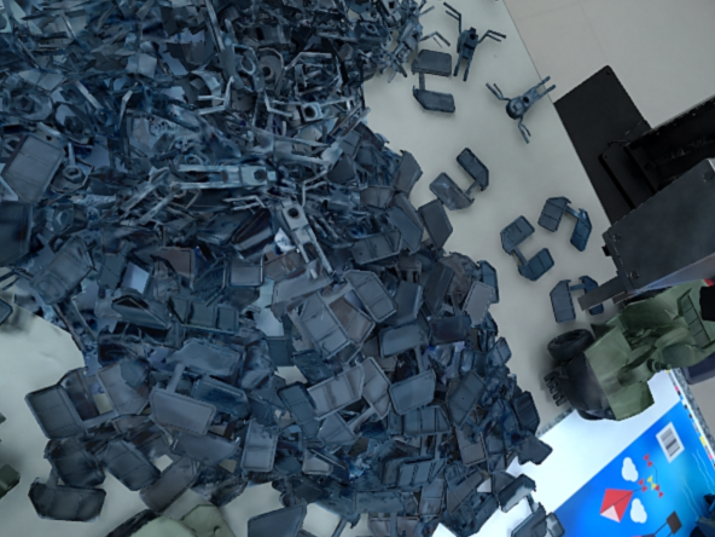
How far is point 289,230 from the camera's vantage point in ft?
0.950

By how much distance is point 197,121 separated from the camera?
0.283m

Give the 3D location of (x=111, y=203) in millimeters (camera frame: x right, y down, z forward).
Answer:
(-154, -41, 290)

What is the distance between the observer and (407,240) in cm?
33.0

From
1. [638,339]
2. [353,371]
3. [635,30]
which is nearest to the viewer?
[353,371]

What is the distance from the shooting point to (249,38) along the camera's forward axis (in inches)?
11.22

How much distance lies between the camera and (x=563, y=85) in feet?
4.392

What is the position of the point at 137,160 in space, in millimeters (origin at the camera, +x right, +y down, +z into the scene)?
(-140, -70, 294)

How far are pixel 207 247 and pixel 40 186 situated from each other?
0.385 feet

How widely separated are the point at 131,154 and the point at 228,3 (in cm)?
12.0

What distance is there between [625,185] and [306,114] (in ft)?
2.913

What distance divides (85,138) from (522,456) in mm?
426

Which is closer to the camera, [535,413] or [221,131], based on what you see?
[221,131]

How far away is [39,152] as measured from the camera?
30.4 cm

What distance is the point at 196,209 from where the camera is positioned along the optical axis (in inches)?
10.97

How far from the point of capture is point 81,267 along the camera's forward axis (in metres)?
0.311

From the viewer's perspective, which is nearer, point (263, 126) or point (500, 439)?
point (263, 126)
